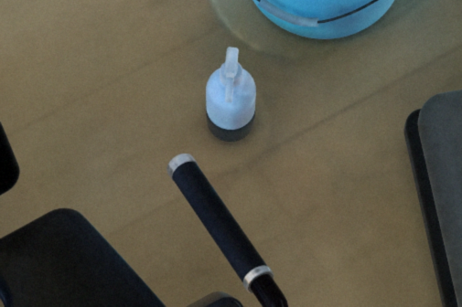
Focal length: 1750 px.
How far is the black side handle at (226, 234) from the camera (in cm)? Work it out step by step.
True size: about 3.0 cm
Edges: (215, 242), (239, 226)
Apparent size = sqrt((239 - 215)^2 + (242 - 226)^2) = 29 px
Depth = focal length * true size / apparent size = 1750 * 3.0 / 29 = 181.0 cm
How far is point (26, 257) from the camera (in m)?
1.90
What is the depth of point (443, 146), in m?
2.32
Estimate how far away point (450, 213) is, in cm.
229.7
